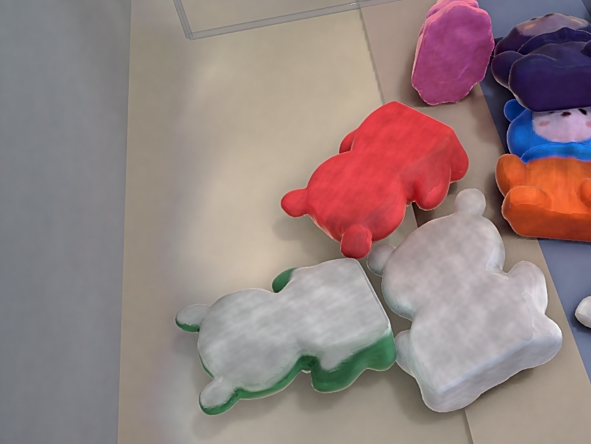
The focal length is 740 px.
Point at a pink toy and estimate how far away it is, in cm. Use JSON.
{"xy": [447, 60], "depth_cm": 24.4}
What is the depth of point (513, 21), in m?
0.278
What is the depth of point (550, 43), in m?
0.235
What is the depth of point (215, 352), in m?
0.191
